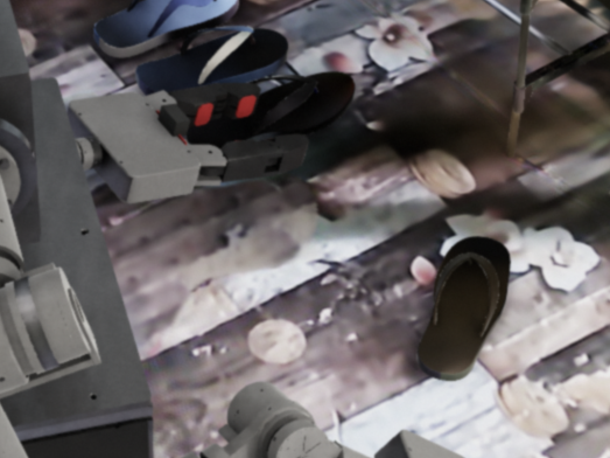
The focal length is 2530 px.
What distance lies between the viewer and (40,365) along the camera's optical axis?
2304 mm

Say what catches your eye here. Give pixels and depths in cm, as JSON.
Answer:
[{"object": "dark flip flop", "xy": [478, 277], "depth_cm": 335.6}, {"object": "shoe rack", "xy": [598, 46], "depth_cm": 351.0}]

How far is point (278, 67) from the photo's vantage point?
11.925 ft

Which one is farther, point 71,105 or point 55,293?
point 71,105

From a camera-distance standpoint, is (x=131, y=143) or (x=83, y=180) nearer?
(x=83, y=180)

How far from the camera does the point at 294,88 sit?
3597mm

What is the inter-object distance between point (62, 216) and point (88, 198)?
0.133ft

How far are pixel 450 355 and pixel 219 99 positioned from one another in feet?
1.647

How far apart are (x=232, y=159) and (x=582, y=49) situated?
52.9 cm

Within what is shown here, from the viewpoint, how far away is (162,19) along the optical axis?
363.2 centimetres

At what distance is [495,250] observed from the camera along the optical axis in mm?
3387

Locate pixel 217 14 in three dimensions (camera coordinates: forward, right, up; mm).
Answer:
(3689, -128, 312)

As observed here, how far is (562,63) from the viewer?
3.478m

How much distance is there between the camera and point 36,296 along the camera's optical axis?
7.525 ft

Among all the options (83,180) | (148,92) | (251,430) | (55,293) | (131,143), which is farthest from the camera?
(148,92)

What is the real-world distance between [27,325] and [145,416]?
1.456ft

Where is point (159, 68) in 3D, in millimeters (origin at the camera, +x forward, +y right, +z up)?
(3606, -208, 229)

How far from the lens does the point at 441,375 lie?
3.241 meters
